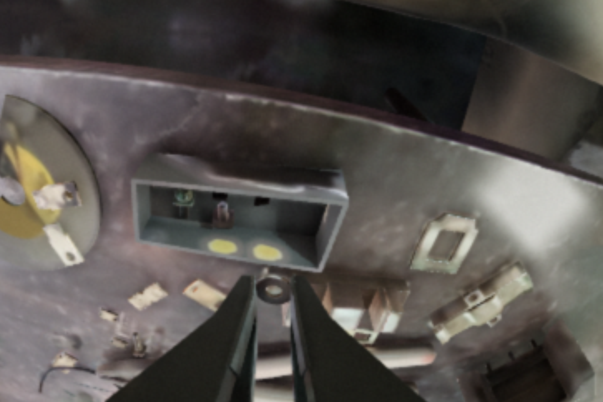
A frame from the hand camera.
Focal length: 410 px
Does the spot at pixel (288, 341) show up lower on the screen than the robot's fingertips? yes
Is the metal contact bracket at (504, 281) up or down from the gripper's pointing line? down
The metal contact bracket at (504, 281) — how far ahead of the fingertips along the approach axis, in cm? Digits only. 4.8
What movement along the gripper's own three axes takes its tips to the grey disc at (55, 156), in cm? 9.9 to the left, 3.2 up, 4.6 forward
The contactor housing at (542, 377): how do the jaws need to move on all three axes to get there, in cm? 18.8 to the right, 12.7 down, 3.2 forward
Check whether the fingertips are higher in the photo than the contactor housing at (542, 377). yes
